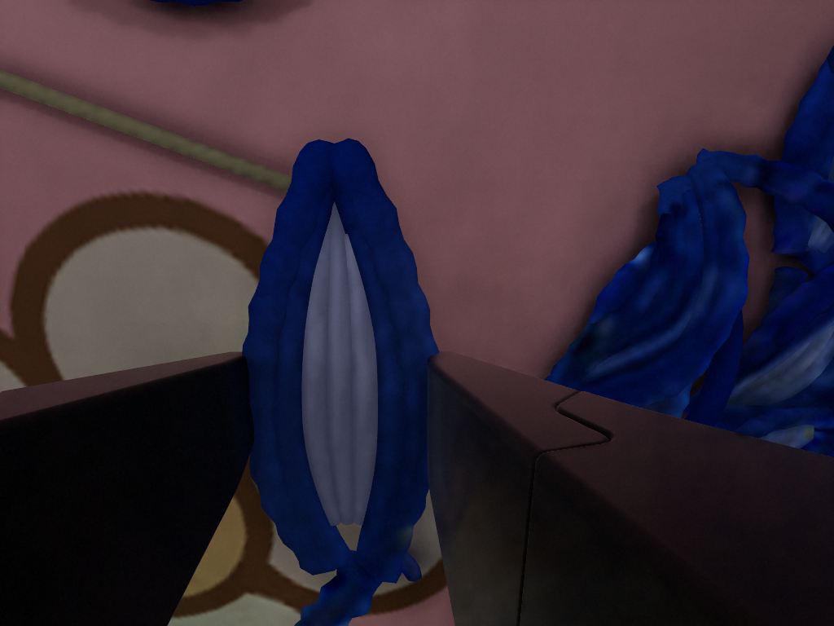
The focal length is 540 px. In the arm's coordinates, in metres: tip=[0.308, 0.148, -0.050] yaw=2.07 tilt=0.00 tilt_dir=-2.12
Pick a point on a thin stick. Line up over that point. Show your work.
Thin stick: pixel (21, 89)
Going straight down, the gripper lands at: (377, 281)
Error right in the image ≈ -0.069 m
Error up in the image ≈ 0.041 m
Image right, in the arm's axes = (cos(yaw), sin(yaw)) = (cos(2.07), sin(2.07)) = (-0.479, 0.878)
Image up, in the arm's axes = (-sin(yaw), cos(yaw)) = (-0.878, -0.479)
Move = error right × image right + error up × image up = -0.069 × (-0.479, 0.878) + 0.041 × (-0.878, -0.479) = (-0.003, -0.080) m
New position = tip + move = (0.308, 0.148) + (-0.003, -0.080) = (0.305, 0.068) m
Distance to move = √((-0.003)² + (-0.080)²) = 0.080 m
Lined up already (within 0.02 m)? 0.080 ≥ 0.02, so no
